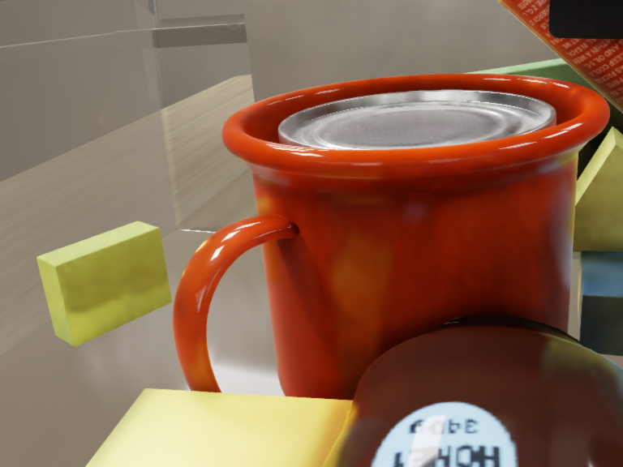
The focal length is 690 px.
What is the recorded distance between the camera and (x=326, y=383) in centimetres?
16.5

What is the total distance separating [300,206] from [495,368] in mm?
55

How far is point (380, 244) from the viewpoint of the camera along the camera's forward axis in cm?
14.3

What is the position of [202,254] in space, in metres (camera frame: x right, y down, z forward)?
(-0.023, 0.005, 0.147)

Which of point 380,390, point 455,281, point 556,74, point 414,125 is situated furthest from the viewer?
point 556,74

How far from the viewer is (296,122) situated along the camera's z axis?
0.603ft

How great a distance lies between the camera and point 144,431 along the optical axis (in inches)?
5.41

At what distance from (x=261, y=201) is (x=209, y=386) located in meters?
0.045

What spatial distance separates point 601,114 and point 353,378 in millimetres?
79

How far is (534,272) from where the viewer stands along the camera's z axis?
5.96 inches

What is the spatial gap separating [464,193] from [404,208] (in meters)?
0.012

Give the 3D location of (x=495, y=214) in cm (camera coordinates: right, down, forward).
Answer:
(3.7, -0.4, 14.1)

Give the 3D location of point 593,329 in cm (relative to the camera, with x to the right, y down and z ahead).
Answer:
(8.1, 2.8, 20.0)

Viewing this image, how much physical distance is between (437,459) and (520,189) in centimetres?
6.6

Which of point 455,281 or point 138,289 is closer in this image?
point 455,281

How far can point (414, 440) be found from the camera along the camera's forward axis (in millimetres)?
101

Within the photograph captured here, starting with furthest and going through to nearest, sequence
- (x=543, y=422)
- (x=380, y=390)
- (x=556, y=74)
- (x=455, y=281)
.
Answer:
(x=556, y=74)
(x=455, y=281)
(x=380, y=390)
(x=543, y=422)

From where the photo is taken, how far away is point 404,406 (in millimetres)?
111

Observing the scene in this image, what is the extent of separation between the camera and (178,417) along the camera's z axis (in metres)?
0.141

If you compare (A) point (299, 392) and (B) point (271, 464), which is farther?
(A) point (299, 392)

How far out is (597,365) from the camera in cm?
12.5

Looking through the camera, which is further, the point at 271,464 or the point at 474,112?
the point at 474,112

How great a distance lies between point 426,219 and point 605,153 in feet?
0.341
